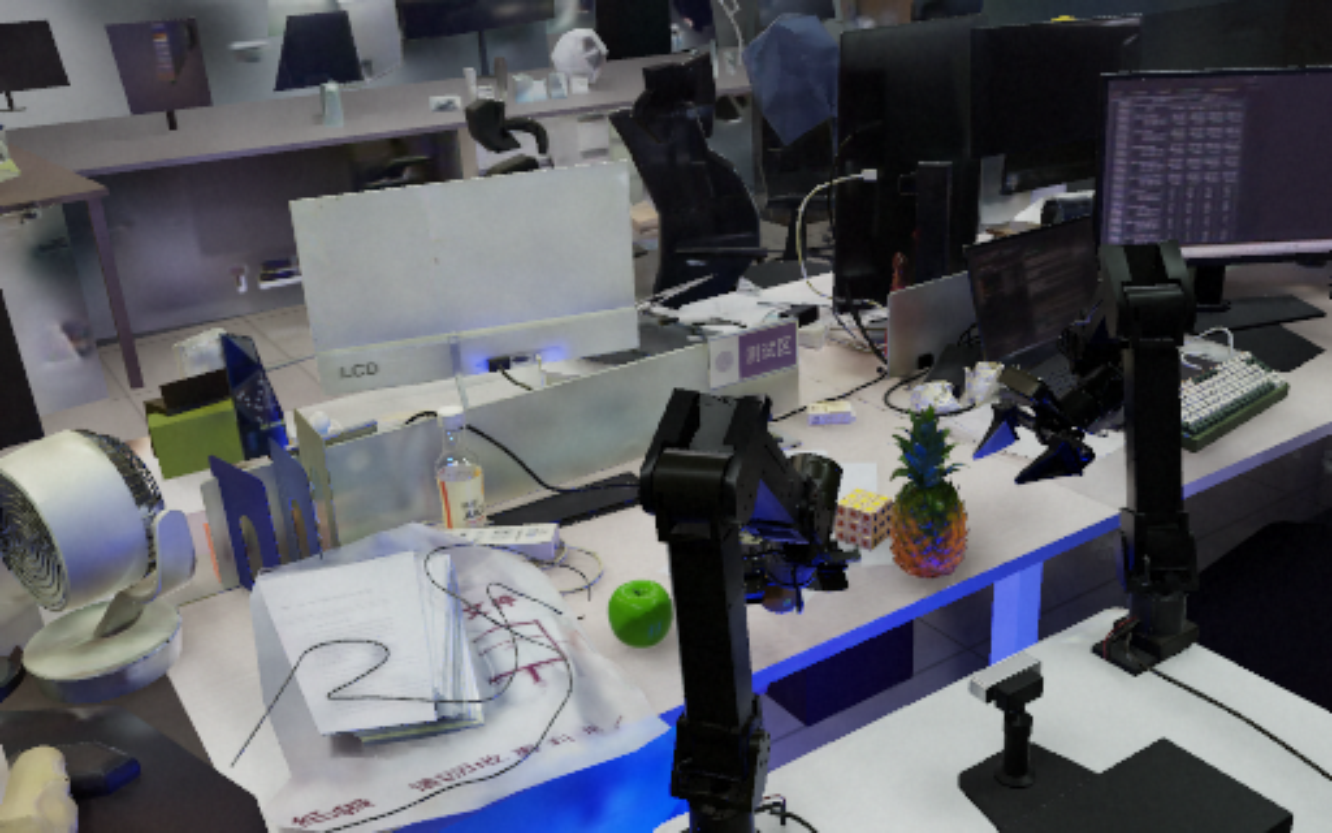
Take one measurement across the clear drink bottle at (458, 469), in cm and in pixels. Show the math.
Physical size ≈ 14.3 cm
Edge pixels: (453, 429), (465, 527)
Size in pixels = sqrt((465 - 453)^2 + (527 - 429)^2) = 99 px
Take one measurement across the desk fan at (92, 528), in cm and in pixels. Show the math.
Physical size ≈ 31.4 cm
Edge pixels: (71, 429), (127, 691)
Size in pixels = sqrt((127 - 71)^2 + (691 - 429)^2) = 268 px
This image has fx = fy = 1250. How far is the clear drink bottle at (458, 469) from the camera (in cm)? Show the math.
Depth = focal length * physical size / size in pixels = 1250 * 14.3 / 99 = 180.6 cm
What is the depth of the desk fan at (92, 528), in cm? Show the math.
Depth = focal length * physical size / size in pixels = 1250 * 31.4 / 268 = 146.5 cm
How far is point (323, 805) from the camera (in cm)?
124.2
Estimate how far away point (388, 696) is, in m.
1.32
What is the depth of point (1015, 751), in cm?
122.1
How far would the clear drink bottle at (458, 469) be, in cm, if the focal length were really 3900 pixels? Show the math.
Depth = focal length * physical size / size in pixels = 3900 * 14.3 / 99 = 563.3 cm
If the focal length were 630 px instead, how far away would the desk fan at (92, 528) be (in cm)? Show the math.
Depth = focal length * physical size / size in pixels = 630 * 31.4 / 268 = 73.8 cm
